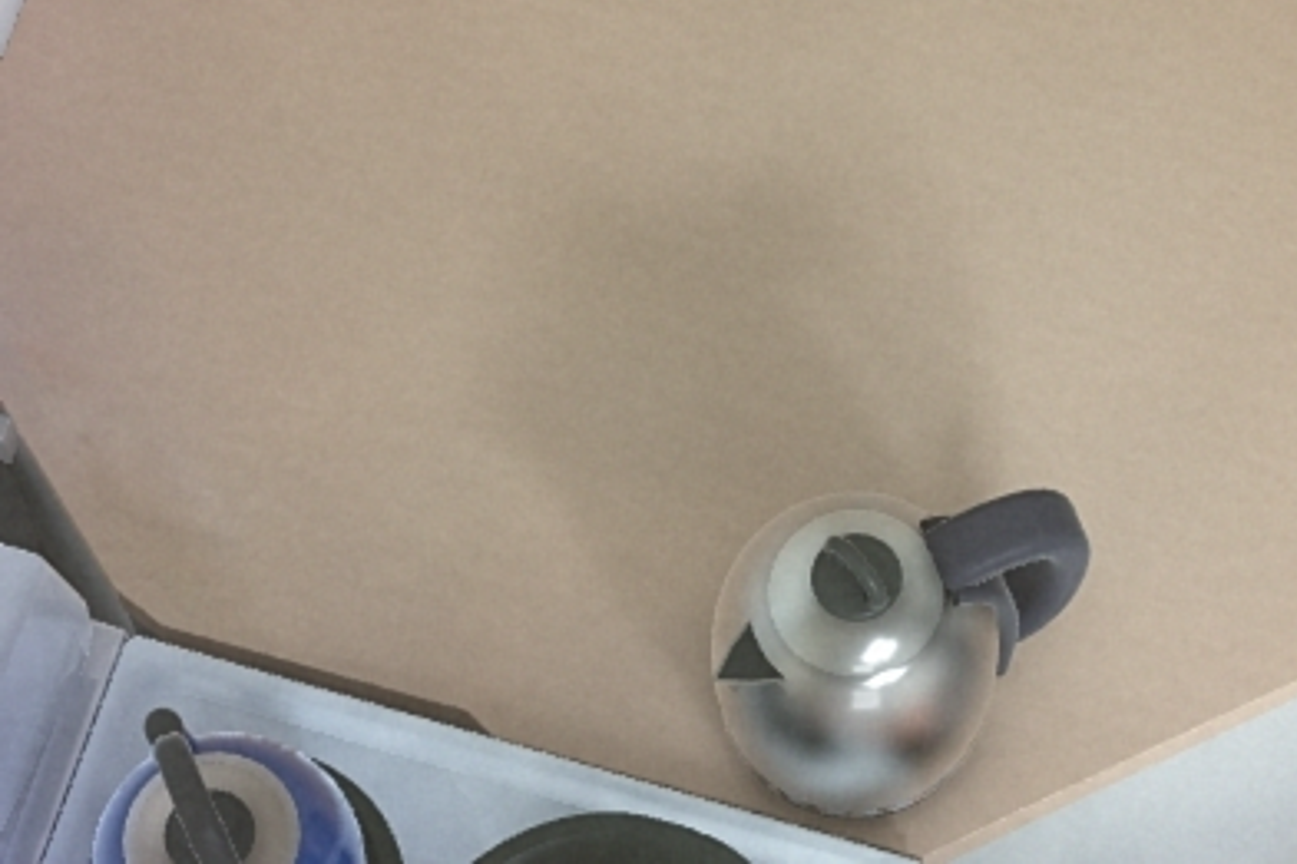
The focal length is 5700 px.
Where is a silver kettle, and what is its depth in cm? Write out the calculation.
Position in the image: (931, 703)
Endpoints: (760, 529), (992, 690)
Span in pixels = √((992 − 760)² + (690 − 529)²) = 282 px
Actual span ≈ 16.7 cm
Distance = focal length × actual span / span in pixels = 5700 × 16.7 / 282 = 337.6 cm
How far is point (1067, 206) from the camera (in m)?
3.60
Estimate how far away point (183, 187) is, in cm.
358.2
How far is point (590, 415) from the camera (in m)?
3.54
